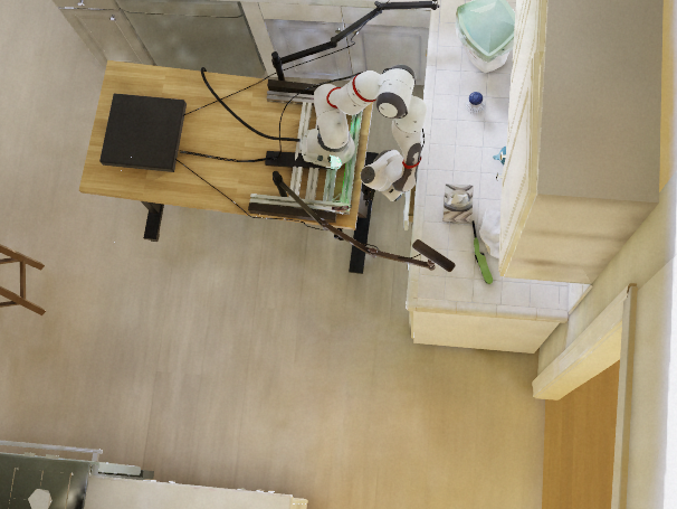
Q: Along the optical axis, what's the offset from the green-handled utensil at pixel (487, 277) to pixel (453, 421) (centimetres)? Just the number.
A: 80
Q: Depth to pixel (86, 388), please. In centimetres, please. Just the number.
A: 455
Q: Please determine how far apart pixel (675, 215) and the cabinet door at pixel (526, 147) are. In centimetres, please. Just the number.
A: 45
Q: is the striped tissue box at pixel (458, 207) nearer to camera compared to pixel (103, 199)
Write 1 for yes and 0 for no.
A: 1
Q: Give me the depth of the cabinet door at pixel (526, 147). In centimetres, please. Just the number.
A: 234
Q: Which has the larger depth value, pixel (250, 330) or pixel (675, 215)?
A: pixel (250, 330)
Q: How far is pixel (339, 409) from where the picture was taken (centimetres)? Just the number.
A: 442
Q: What's the distance from my viewpoint to pixel (54, 256) (centimetres)? Just the number.
A: 475
